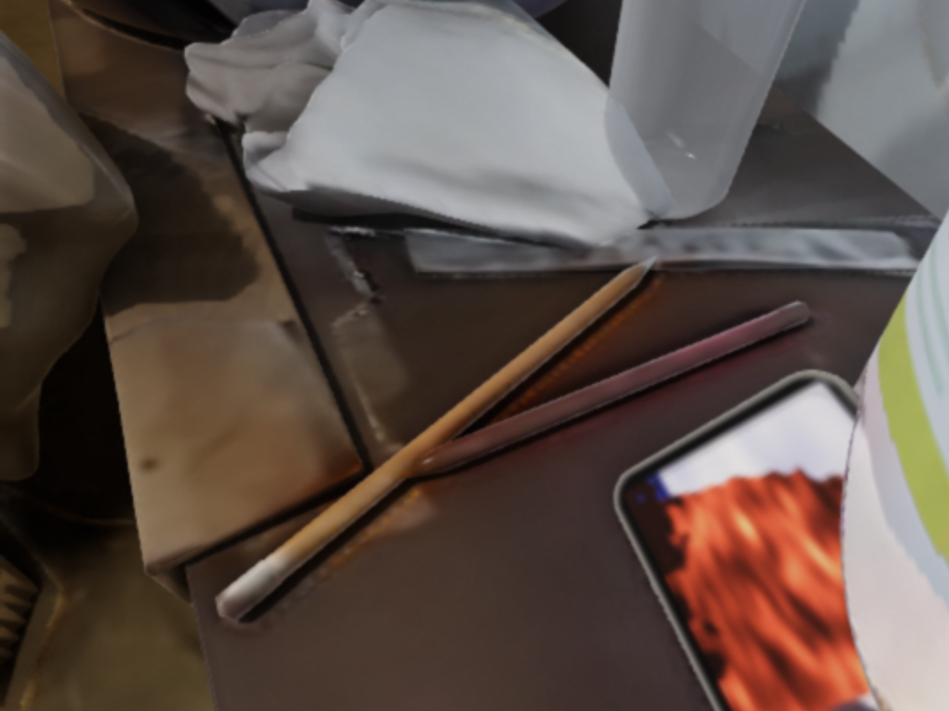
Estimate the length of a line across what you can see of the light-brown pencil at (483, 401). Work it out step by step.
Physical span ≈ 17.6 cm
Edge pixels: (218, 614), (644, 273)
Apparent span = sqrt((644 - 218)^2 + (614 - 273)^2) = 546 px
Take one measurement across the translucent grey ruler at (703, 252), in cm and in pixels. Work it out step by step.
Physical span ≈ 20.5 cm
Edge pixels: (408, 252), (913, 252)
Apparent span = 913 - 408 = 505 px
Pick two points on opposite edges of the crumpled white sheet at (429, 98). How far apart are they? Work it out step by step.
Physical span ≈ 16.8 cm
Edge pixels: (188, 67), (604, 121)
Apparent span = sqrt((604 - 188)^2 + (121 - 67)^2) = 419 px
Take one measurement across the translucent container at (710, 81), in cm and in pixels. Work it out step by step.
Physical span ≈ 5.8 cm
Edge pixels: (613, 66), (767, 91)
Apparent span = sqrt((767 - 613)^2 + (91 - 66)^2) = 156 px
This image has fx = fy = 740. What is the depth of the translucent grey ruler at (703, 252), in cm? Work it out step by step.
Distance = focal length * physical span / apparent span = 740 * 20.5 / 505 = 30.0 cm
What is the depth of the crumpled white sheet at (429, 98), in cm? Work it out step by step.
Distance = focal length * physical span / apparent span = 740 * 16.8 / 419 = 29.7 cm
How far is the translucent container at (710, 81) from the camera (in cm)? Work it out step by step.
Distance = focal length * physical span / apparent span = 740 * 5.8 / 156 = 27.5 cm
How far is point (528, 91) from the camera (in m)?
0.291
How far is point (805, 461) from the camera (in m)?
0.181
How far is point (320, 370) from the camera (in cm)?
23.3
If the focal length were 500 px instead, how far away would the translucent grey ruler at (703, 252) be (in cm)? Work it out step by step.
Distance = focal length * physical span / apparent span = 500 * 20.5 / 505 = 20.3 cm
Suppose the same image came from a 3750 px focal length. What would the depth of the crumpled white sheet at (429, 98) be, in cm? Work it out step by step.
Distance = focal length * physical span / apparent span = 3750 * 16.8 / 419 = 150.4 cm
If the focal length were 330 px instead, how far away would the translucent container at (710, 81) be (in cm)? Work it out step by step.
Distance = focal length * physical span / apparent span = 330 * 5.8 / 156 = 12.3 cm
